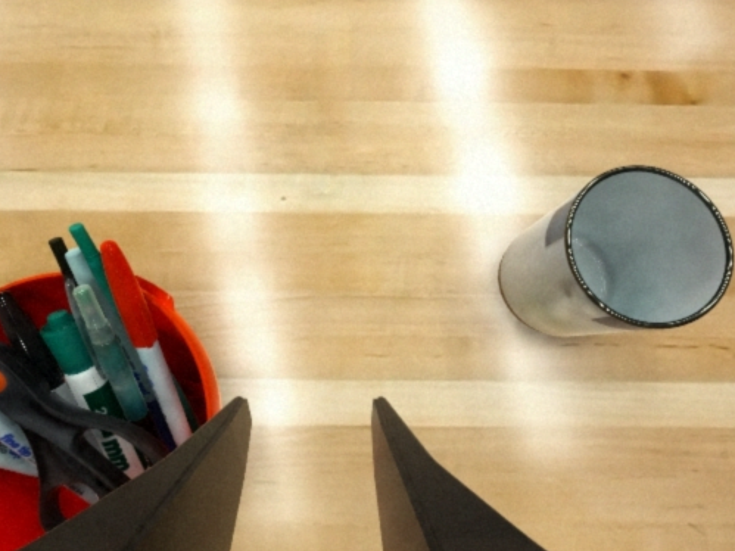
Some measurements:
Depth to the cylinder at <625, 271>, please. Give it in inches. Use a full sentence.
Looking through the camera, the cylinder at <625, 271> is about 11.6in away.
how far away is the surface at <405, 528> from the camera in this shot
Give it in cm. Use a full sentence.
The distance between the lens and the surface at <405, 528> is 7.5cm.
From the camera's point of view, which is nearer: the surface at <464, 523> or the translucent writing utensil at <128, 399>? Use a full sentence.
In this photo, of the surface at <464, 523> and the translucent writing utensil at <128, 399>, the one closer to the camera is the surface at <464, 523>.
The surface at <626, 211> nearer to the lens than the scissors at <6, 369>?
No.
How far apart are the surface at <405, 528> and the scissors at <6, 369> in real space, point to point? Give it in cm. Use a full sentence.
The distance from the surface at <405, 528> to the scissors at <6, 369> is 20.2cm.
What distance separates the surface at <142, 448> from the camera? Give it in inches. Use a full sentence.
In camera coordinates, the surface at <142, 448> has a depth of 8.2in.
